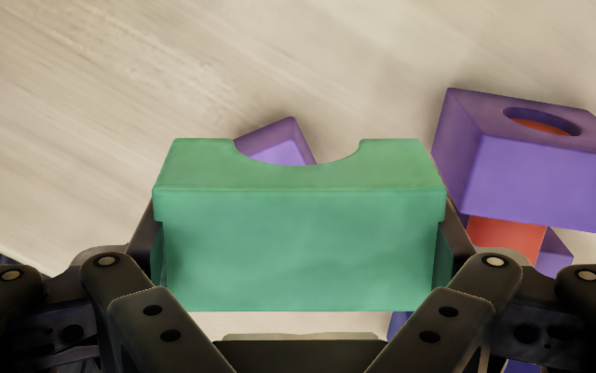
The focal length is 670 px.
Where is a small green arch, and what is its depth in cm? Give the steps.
Location: (379, 234)
Endpoints: (163, 225), (437, 225)
Span in pixels = 437 − 163 = 274 px
Physical span ≈ 7.0 cm
Distance = focal length × physical span / span in pixels = 670 × 7.0 / 274 = 17.1 cm
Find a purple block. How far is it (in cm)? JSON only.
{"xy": [474, 162], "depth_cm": 28.0}
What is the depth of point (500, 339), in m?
0.148
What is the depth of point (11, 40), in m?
0.334
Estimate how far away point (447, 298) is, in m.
0.127
